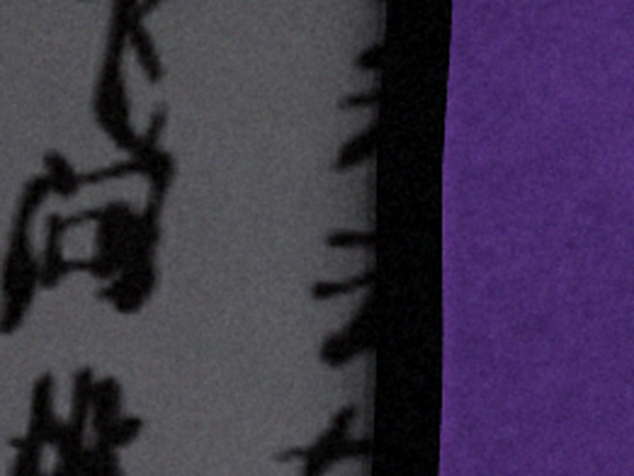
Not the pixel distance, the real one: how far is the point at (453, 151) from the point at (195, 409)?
0.038 meters

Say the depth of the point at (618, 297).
0.098 meters

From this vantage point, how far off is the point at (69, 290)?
0.115 meters

